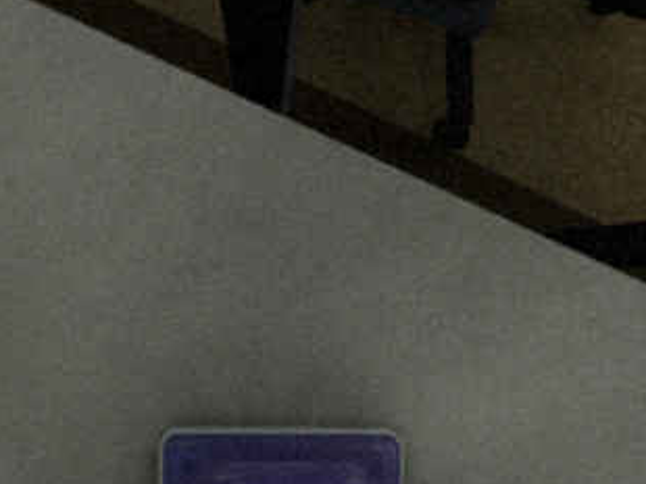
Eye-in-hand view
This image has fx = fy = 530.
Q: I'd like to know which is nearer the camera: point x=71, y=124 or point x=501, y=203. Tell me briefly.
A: Point x=71, y=124.
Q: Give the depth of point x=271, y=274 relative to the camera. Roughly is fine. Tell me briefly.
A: 23 centimeters.
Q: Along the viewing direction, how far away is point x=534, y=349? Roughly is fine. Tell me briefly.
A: Estimated at 24 centimeters.
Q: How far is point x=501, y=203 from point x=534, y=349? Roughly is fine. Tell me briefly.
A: Roughly 92 centimeters.
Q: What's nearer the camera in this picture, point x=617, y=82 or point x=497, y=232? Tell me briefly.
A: Point x=497, y=232 is nearer.
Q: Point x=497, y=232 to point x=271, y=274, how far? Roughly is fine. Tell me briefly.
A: Approximately 10 centimeters.
